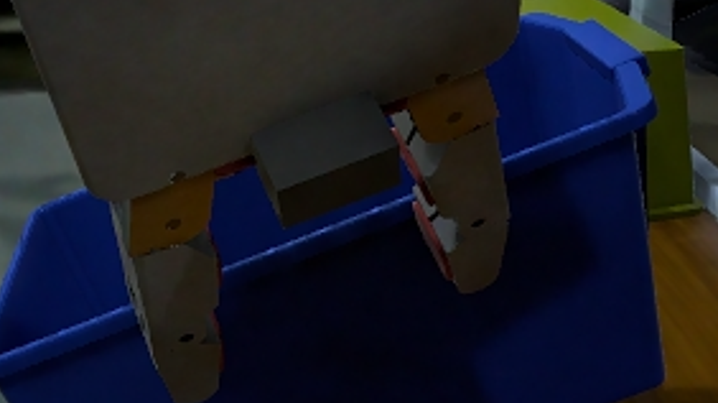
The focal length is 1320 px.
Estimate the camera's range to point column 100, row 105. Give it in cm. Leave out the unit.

36.3

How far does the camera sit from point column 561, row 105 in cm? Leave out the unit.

74.5

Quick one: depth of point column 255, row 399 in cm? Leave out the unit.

60.3

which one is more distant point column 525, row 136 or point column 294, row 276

point column 525, row 136

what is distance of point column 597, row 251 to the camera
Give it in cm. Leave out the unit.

59.6

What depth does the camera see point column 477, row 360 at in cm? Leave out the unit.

61.0

